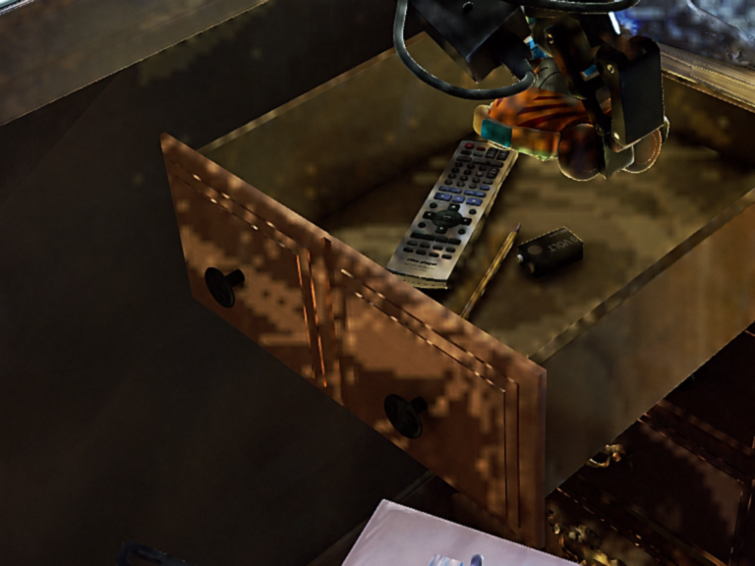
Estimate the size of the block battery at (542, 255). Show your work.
Physical size ≈ 4.9 cm
Edges: (520, 265), (580, 239)
Size in the image = √((580 - 520)² + (265 - 239)²) = 65 px
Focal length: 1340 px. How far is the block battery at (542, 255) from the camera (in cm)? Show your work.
Depth = focal length × physical size / size in the image = 1340 × 4.9 / 65 = 101.0 cm
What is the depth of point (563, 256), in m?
1.00
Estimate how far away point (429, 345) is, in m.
0.79
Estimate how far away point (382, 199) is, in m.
1.09
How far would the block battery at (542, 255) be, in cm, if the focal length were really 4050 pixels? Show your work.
Depth = focal length × physical size / size in the image = 4050 × 4.9 / 65 = 305.3 cm
